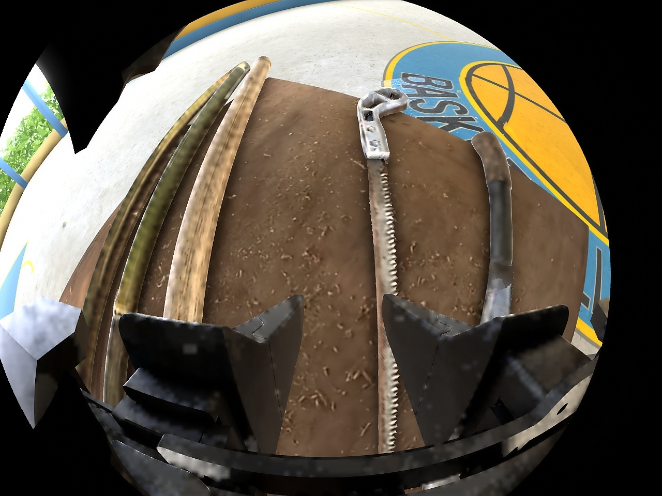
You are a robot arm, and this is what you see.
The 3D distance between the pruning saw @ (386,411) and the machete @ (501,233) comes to 16.5 centimetres.
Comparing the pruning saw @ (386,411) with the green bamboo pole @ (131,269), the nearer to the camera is the pruning saw.
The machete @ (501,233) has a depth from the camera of 16.6 centimetres.
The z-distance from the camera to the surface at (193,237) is 17.6 centimetres.
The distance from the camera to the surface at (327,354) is 16.0 centimetres.
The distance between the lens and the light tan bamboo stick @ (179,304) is 15.1 centimetres.
